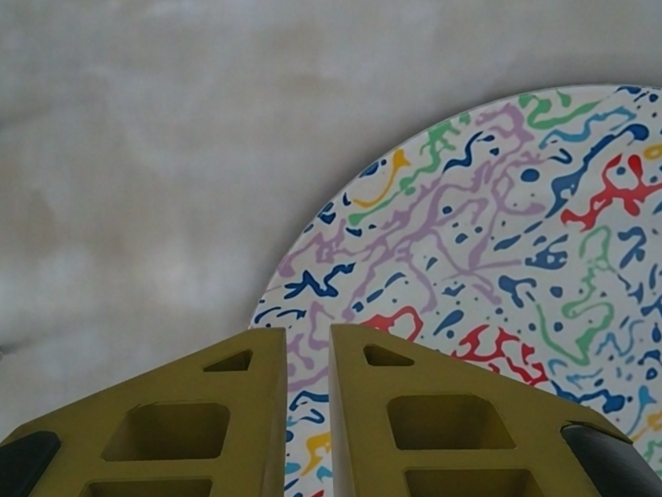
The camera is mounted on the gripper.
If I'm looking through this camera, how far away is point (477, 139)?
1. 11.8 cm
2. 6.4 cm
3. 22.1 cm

3

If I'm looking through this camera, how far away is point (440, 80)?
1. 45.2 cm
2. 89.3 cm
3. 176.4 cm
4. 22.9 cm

4

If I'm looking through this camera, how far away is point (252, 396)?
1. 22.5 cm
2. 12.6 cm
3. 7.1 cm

3

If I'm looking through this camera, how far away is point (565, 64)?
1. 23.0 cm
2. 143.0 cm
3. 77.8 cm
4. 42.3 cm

1

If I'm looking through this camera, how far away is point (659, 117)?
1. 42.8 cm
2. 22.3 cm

2

